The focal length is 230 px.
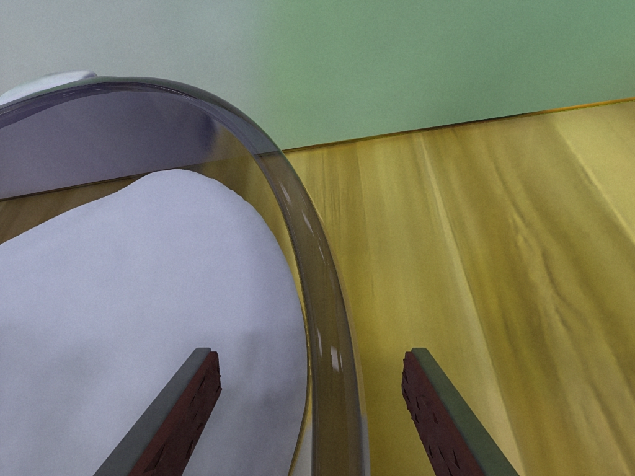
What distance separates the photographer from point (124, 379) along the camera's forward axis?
0.374ft

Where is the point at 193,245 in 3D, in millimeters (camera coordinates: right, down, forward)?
(-80, 5, 144)

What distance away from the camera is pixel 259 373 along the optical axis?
0.12 meters

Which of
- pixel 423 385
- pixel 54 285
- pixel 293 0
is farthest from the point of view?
pixel 293 0

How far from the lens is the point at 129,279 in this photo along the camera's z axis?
0.14 m

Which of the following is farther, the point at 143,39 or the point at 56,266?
the point at 143,39

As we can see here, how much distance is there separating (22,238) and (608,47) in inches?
21.27

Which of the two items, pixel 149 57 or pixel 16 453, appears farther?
pixel 149 57

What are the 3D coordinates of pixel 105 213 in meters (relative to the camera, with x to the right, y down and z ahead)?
(-0.150, -0.017, 0.159)

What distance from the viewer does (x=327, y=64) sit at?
0.747ft

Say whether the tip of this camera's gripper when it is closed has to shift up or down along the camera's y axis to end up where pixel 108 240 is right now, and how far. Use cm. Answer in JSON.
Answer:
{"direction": "up", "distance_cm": 4.4}

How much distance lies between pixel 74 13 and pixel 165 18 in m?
0.08

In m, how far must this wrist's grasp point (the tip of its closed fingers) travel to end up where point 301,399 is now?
0.07

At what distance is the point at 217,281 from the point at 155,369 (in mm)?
51

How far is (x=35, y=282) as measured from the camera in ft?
0.50

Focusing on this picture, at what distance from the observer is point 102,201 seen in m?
0.19

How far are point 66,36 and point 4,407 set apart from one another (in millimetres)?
299

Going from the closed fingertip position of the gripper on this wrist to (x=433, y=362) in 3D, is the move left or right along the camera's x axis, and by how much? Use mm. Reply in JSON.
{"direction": "right", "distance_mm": 38}

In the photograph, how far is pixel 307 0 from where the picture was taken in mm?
191

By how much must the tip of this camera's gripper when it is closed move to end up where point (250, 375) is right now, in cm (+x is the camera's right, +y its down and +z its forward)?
(-3.3, 2.6, 4.0)

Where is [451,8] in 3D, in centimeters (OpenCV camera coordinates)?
(11.5, -19.8, 19.4)

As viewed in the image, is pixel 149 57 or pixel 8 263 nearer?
pixel 8 263

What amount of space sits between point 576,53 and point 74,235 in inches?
18.16

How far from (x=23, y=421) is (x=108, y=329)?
0.06 m

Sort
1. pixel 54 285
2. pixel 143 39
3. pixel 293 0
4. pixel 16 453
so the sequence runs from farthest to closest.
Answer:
pixel 143 39 > pixel 293 0 > pixel 54 285 > pixel 16 453

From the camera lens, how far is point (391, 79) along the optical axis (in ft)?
0.78

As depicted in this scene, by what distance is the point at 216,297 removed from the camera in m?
0.13
